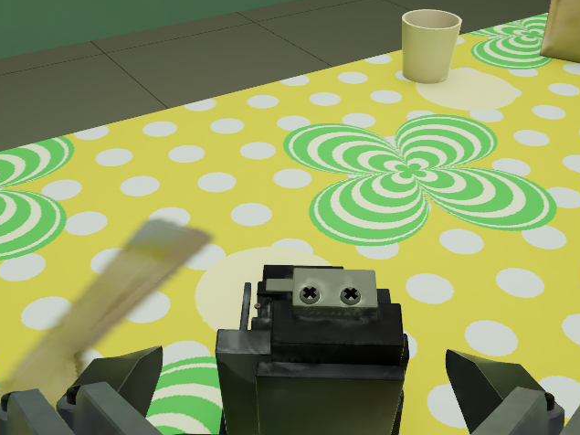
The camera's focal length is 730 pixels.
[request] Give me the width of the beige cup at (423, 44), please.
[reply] 45mm
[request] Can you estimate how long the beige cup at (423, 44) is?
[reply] 66mm
